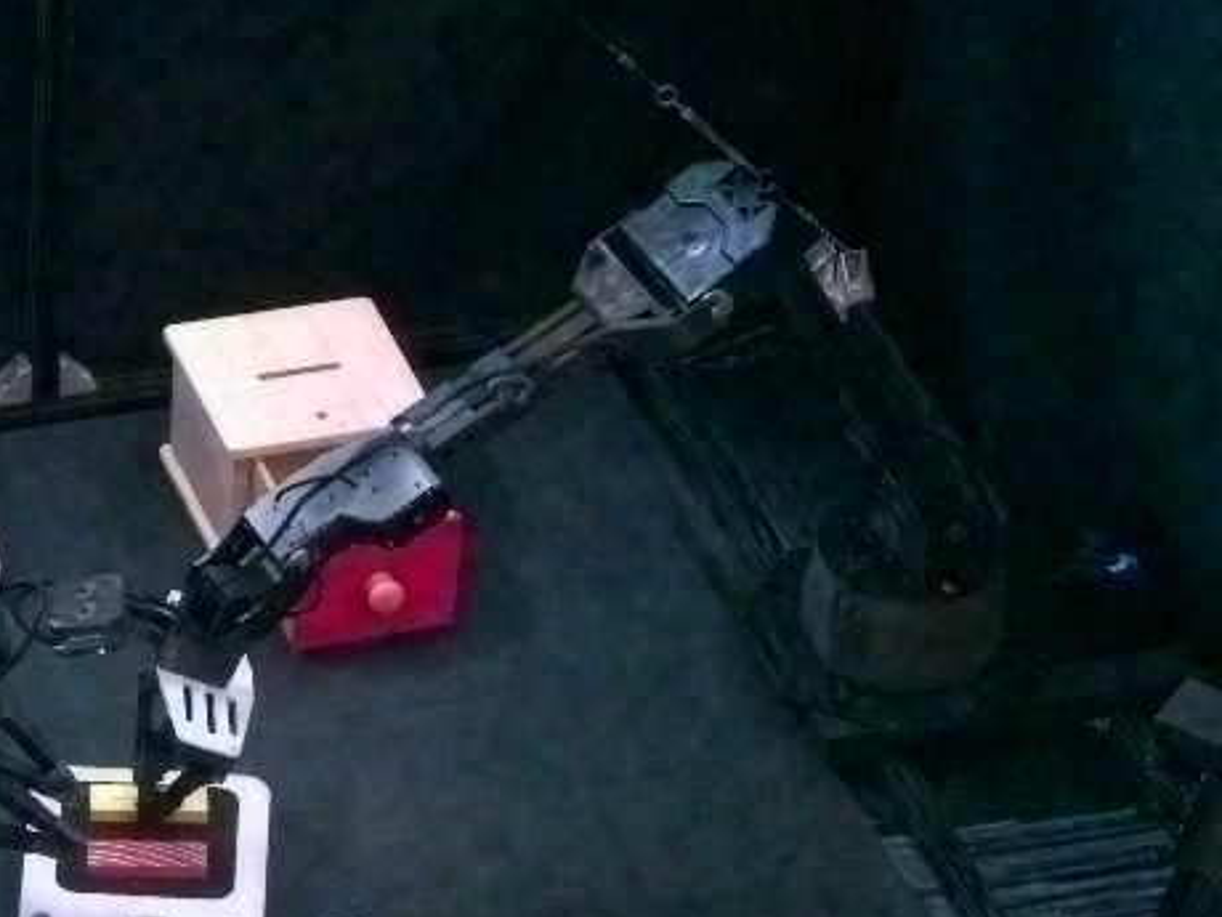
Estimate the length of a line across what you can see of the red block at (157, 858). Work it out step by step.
Real size ≈ 7.5 cm
Endpoints: (88, 858), (206, 858)
Apparent size = 206 - 88 = 118 px
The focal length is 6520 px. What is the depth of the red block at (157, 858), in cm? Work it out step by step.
Depth = focal length · real size / apparent size = 6520 · 7.5 / 118 = 414.4 cm
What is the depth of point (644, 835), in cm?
423.1
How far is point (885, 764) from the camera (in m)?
4.271
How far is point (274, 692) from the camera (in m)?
4.335
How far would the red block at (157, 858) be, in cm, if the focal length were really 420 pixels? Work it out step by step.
Depth = focal length · real size / apparent size = 420 · 7.5 / 118 = 26.7 cm
